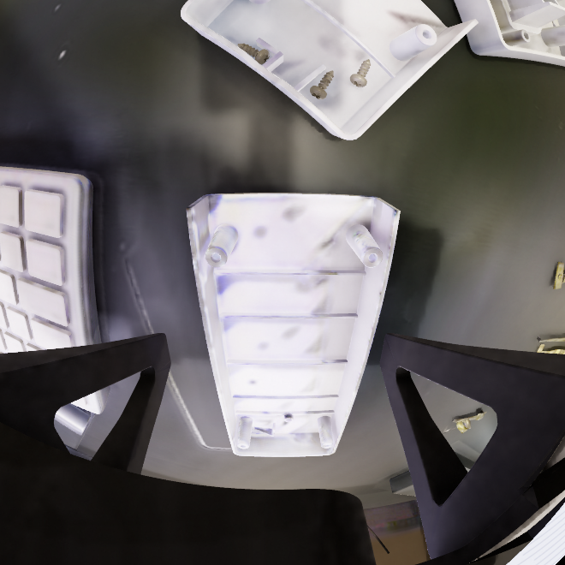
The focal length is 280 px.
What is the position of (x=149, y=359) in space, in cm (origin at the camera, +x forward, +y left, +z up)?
(8.0, 4.2, -2.5)

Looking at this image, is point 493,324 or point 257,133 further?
point 493,324

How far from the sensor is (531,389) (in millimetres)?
32

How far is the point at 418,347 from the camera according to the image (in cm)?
7.3

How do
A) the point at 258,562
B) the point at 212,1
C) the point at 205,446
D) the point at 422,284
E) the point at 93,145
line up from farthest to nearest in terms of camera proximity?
the point at 205,446, the point at 422,284, the point at 93,145, the point at 212,1, the point at 258,562

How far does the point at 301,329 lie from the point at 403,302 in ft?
0.147

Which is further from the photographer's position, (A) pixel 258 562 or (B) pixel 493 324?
(B) pixel 493 324

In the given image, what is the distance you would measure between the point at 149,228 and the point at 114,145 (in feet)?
0.110

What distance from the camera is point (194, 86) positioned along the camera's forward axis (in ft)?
0.225

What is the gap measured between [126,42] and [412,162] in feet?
0.349

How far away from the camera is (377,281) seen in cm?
8.9

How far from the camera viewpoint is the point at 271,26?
0.058 meters

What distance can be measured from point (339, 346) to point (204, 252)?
0.071 m

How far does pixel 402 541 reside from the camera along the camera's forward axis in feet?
0.869

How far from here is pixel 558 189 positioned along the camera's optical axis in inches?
3.22

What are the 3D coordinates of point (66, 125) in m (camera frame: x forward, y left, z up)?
(0.069, 0.080, 0.058)

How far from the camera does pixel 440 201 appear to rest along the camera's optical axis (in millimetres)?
89
